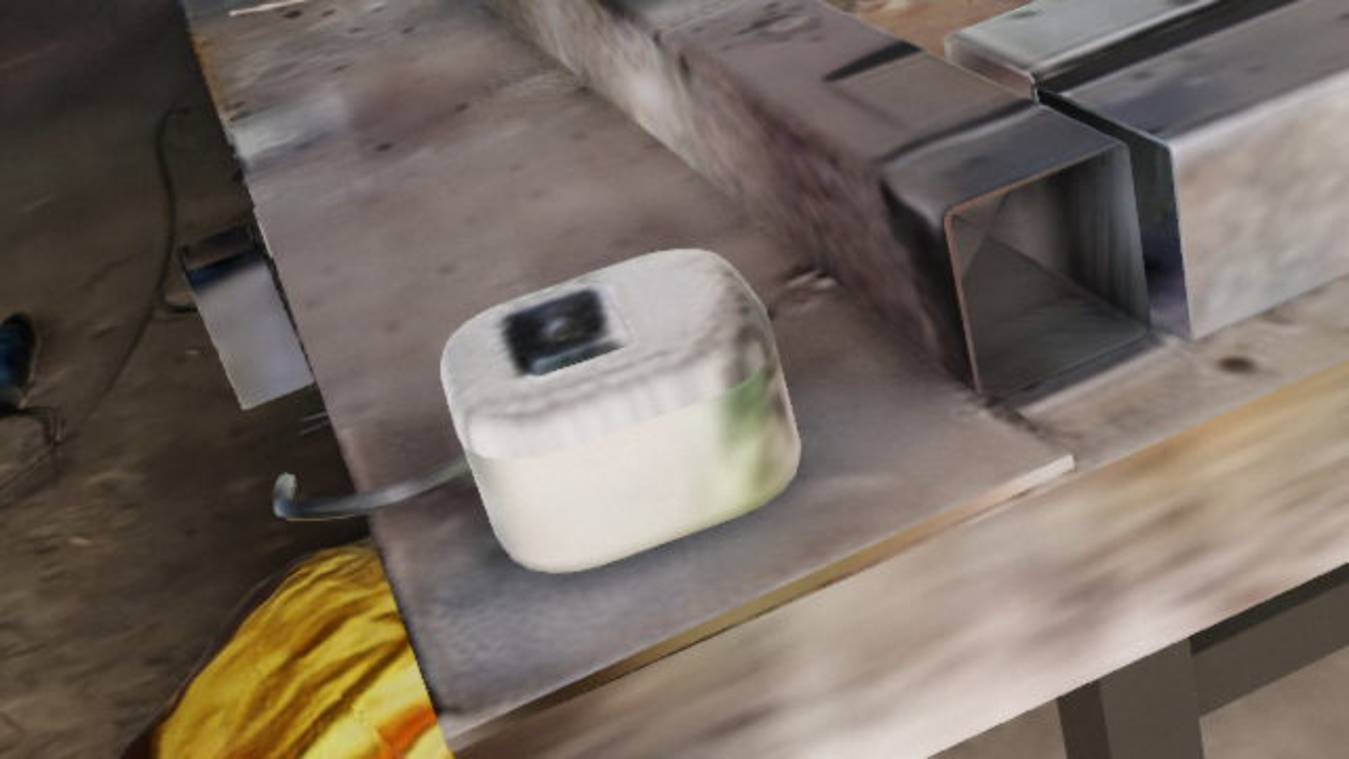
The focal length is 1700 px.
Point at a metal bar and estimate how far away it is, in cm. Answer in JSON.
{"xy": [936, 230], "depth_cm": 31.2}
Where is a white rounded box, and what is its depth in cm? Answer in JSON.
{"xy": [605, 405], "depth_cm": 28.9}
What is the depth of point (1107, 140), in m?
0.315
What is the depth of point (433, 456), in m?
0.358
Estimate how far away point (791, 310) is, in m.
0.374
